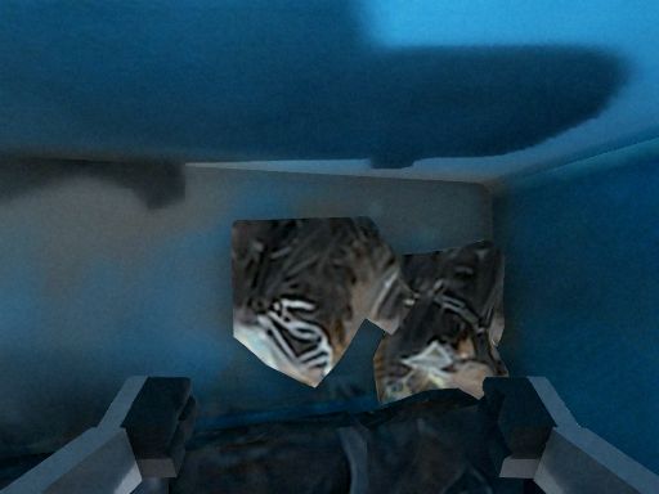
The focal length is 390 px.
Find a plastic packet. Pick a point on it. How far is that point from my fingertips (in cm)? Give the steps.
Where the fingertips would meet: at (336, 390), depth: about 10.7 cm
Plastic packet: at (331, 291), depth: about 15.0 cm
Ahead = object depth - fingertip depth = 15.0 - 10.7 = 4.3 cm
Right of the fingertips: about -0.1 cm
Down from the fingertips: about -2.2 cm
Distance = sqrt(ahead^2 + right^2 + down^2) = sqrt(4.3^2 + (-0.1)^2 + (-2.2)^2) = 4.8 cm
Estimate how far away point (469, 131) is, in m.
0.13
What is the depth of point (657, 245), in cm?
13.1
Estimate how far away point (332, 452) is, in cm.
15.1
